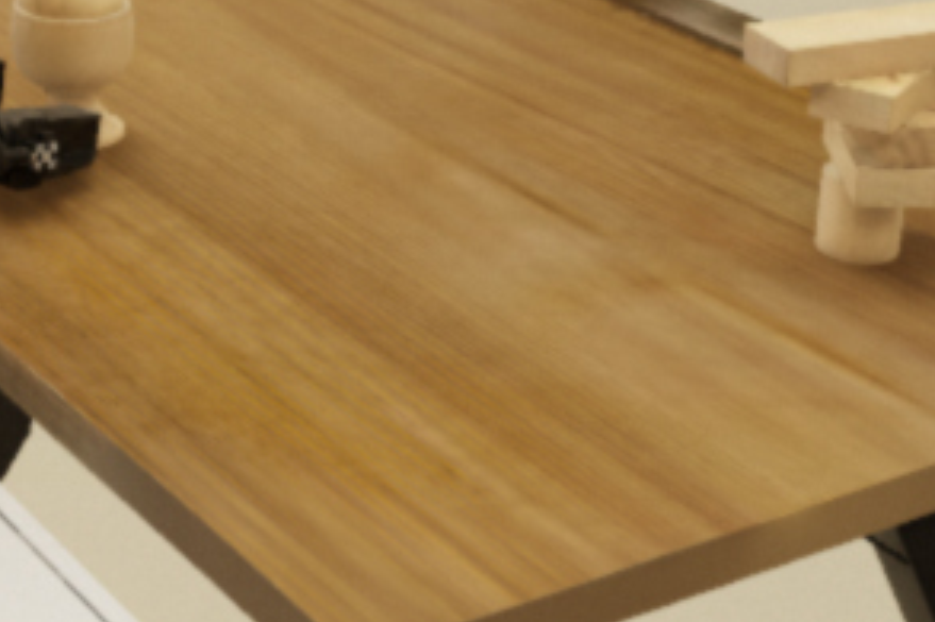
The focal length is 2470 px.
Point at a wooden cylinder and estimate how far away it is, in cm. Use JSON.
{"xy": [869, 247], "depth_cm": 89.5}
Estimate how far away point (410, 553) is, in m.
0.71
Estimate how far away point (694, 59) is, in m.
1.10
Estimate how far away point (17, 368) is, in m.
0.83
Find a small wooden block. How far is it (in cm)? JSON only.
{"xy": [898, 106], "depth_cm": 85.3}
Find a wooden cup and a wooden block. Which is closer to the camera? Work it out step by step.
Wooden cup: at (78, 68), depth ≈ 97.5 cm
Wooden block: at (933, 148), depth ≈ 86.5 cm
Comparison: 86.5 < 97.5
Answer: wooden block
